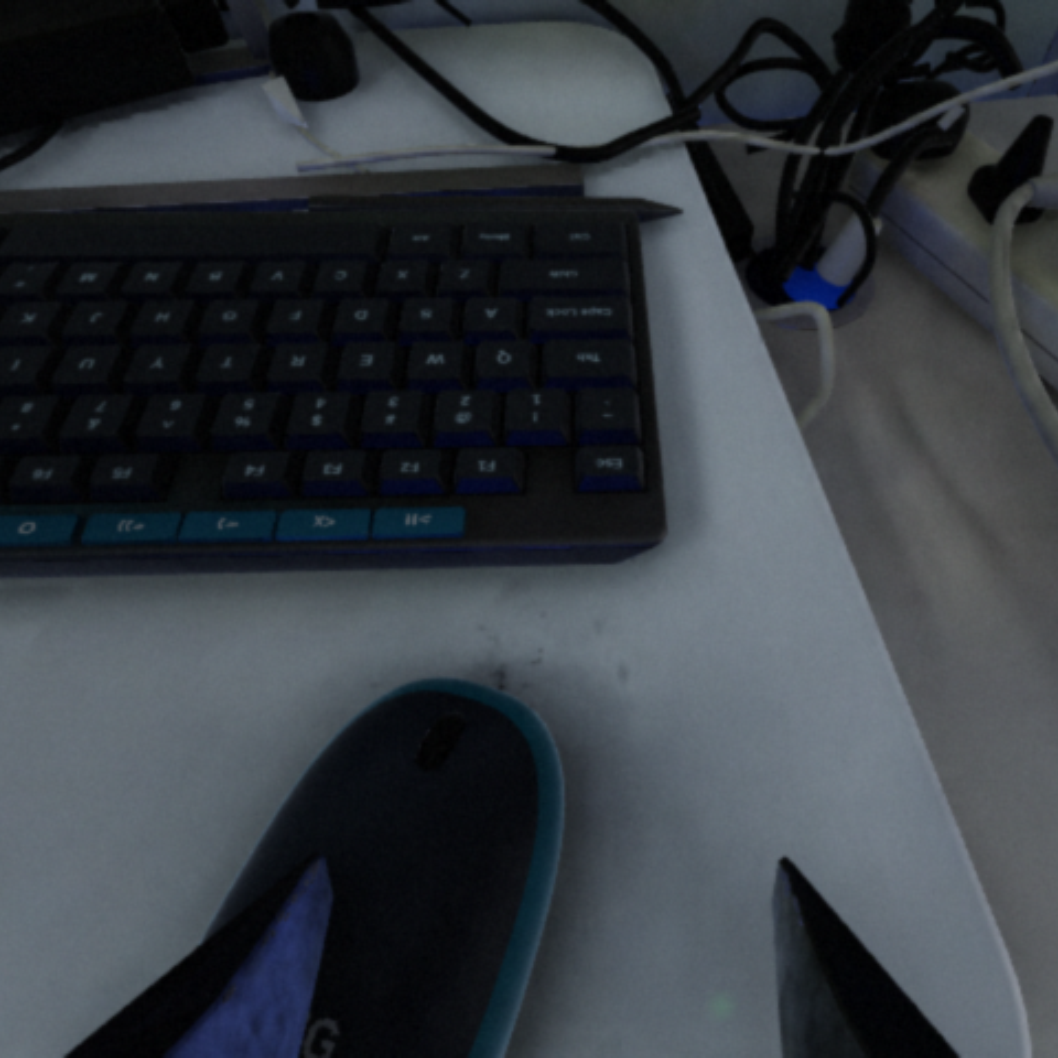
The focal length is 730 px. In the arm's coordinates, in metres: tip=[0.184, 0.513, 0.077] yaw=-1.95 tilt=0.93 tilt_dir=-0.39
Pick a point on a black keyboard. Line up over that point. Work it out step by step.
Black keyboard: pixel (497, 419)
Spot straight below the gripper: (567, 934)
Gap right in the image ~ -0.024 m
Gap up in the image ~ 0.120 m
Image right, in the arm's axes = (cos(yaw), sin(yaw)) = (cos(-1.95), sin(-1.95)) = (-0.370, -0.929)
Image up, in the arm's axes = (-sin(yaw), cos(yaw)) = (0.929, -0.370)
Move = gap right * image right + gap up * image up = -0.024 * (-0.370, -0.929) + 0.120 * (0.929, -0.370) = (0.120, -0.022) m
New position = tip + move = (0.184, 0.513) + (0.120, -0.022) = (0.304, 0.491) m
Distance to move = sqrt(0.120**2 + (-0.022)**2) = 0.122 m
Lined up already (within 0.02 m)? 0.122 >= 0.02, so no
